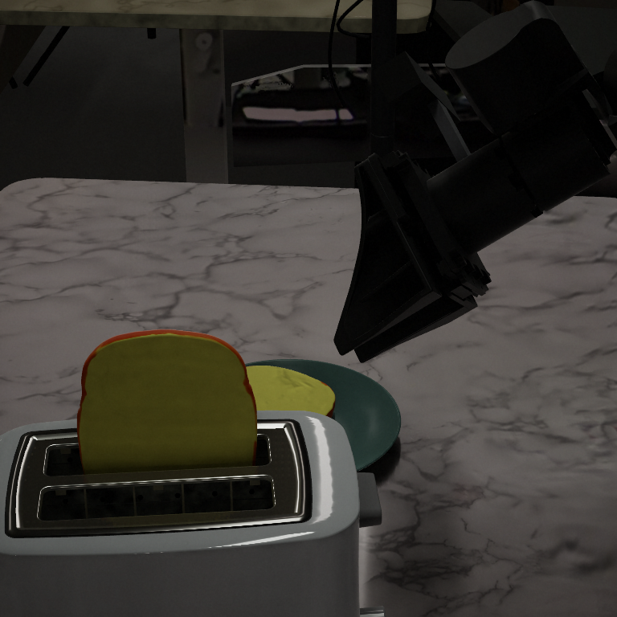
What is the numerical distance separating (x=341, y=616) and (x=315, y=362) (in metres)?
0.43

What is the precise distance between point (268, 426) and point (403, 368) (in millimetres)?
399

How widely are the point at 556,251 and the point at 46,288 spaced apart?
50.6 cm

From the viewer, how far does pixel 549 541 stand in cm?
105.8

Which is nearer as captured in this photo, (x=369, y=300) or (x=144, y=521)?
(x=144, y=521)

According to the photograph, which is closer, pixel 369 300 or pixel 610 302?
pixel 369 300

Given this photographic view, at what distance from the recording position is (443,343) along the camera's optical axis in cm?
130.7

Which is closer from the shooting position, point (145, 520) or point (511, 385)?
point (145, 520)

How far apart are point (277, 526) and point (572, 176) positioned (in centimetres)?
29.4

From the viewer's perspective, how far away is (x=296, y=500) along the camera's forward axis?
0.82 meters

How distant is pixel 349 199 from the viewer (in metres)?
1.58

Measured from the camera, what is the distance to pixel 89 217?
60.69 inches

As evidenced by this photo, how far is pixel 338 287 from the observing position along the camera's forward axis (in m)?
1.40

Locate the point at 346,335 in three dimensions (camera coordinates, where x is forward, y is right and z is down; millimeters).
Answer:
(944, 25, 17)

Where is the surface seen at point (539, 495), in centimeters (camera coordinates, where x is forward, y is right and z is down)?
(110.7, 17.5, 14.2)

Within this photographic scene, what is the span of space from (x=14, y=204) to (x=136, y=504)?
78.6 centimetres

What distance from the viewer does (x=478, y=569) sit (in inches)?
40.57

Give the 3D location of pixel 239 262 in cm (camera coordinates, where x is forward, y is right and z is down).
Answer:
(144.8, -6.9, -4.6)

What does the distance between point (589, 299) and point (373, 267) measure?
489 mm

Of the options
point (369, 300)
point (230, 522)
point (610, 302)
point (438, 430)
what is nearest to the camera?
point (230, 522)

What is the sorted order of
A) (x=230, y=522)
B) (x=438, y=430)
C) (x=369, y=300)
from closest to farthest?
(x=230, y=522) → (x=369, y=300) → (x=438, y=430)

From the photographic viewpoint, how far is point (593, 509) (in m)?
1.09

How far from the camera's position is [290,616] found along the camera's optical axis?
32.05 inches
